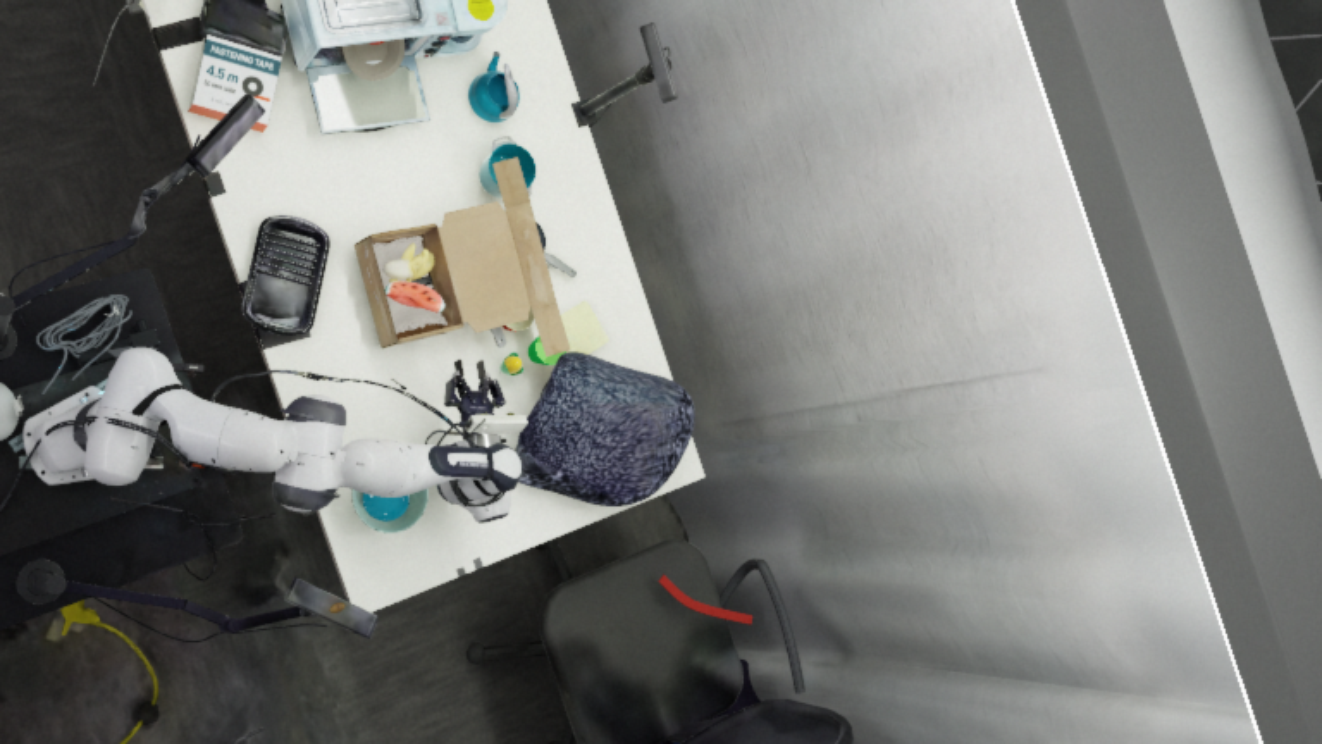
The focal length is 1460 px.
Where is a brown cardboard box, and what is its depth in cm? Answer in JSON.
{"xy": [505, 285], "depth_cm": 324.5}
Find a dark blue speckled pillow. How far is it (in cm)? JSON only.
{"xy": [603, 422], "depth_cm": 324.9}
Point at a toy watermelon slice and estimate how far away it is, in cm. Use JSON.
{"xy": [405, 295], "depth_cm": 317.1}
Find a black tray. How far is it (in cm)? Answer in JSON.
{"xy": [283, 271], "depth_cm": 314.4}
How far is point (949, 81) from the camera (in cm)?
277.6
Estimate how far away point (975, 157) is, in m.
2.77
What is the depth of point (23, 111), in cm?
367.1
